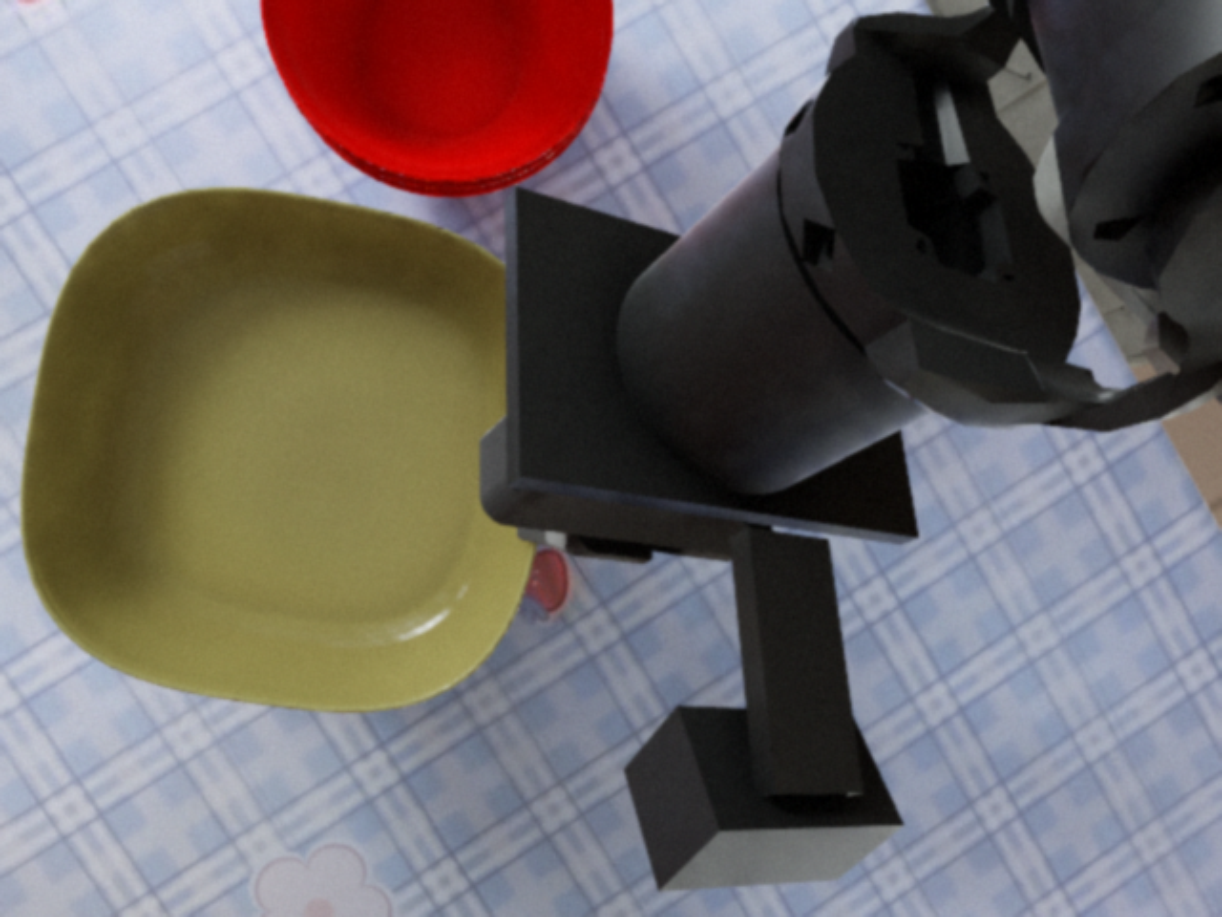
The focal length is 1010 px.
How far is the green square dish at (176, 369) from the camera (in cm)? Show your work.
Physical span ≈ 14.8 cm
Edge pixels: (251, 702), (323, 198)
Span in the image = √((323 - 251)² + (702 - 198)²) = 509 px
Depth = focal length · physical span / span in the image = 1010 · 14.8 / 509 = 29.4 cm
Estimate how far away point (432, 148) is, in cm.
36.0
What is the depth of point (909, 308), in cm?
15.5
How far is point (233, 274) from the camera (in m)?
0.312
